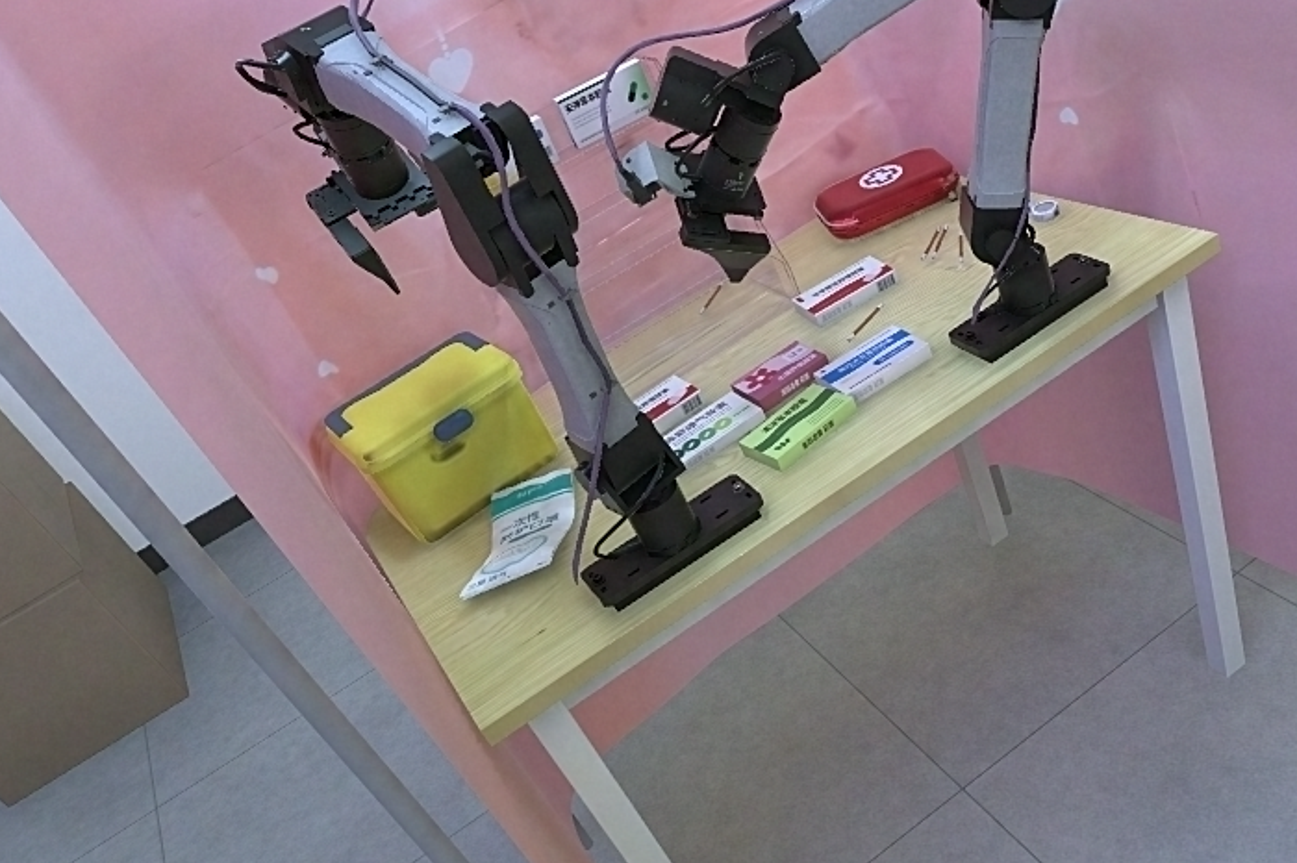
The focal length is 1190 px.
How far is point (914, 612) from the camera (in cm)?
216.4
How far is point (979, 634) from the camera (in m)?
2.07
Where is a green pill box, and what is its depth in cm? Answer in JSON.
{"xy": [834, 406], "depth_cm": 134.3}
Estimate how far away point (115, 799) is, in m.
2.49
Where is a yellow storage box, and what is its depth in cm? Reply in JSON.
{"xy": [465, 439], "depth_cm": 141.2}
